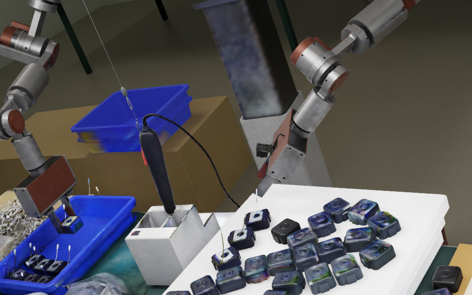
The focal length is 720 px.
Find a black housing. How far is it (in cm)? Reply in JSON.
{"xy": [447, 279], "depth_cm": 133.1}
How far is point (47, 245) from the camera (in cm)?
201.8
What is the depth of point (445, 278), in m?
1.335
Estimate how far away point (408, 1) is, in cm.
150.4
